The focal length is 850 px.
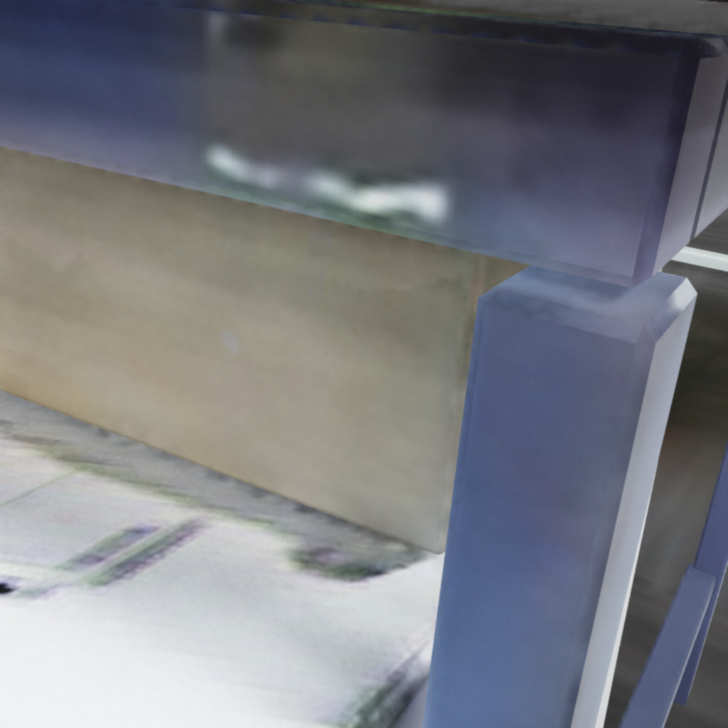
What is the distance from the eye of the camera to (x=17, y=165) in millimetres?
343

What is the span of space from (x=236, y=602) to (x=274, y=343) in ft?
0.29

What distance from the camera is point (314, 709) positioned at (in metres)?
0.23

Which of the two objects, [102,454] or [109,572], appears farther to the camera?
[102,454]

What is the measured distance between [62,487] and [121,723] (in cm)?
12.6

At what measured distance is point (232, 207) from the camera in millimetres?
292

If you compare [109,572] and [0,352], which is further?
[0,352]

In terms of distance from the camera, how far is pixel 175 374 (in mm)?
332

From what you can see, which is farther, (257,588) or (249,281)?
(249,281)

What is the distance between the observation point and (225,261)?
11.86 inches

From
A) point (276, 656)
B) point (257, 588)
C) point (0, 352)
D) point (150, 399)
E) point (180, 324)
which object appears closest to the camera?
point (276, 656)

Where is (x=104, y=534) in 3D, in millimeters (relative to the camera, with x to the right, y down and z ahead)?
(-91, 60, 298)

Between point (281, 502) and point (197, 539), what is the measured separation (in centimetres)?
3.8

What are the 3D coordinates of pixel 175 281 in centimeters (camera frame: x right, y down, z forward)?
(-7.0, -3.0, 31.7)

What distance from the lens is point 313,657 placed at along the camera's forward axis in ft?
0.81

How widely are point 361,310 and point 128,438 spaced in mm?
137

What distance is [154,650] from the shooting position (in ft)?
0.81

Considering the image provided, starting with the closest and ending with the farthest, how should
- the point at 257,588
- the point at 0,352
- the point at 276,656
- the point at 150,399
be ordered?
the point at 276,656
the point at 257,588
the point at 150,399
the point at 0,352

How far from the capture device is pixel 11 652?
0.24 metres

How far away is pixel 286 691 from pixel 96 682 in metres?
0.05

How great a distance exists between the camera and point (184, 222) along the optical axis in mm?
306

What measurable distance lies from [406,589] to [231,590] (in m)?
0.06

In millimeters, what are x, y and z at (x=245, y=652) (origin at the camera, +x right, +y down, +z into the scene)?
(-34, 84, 248)
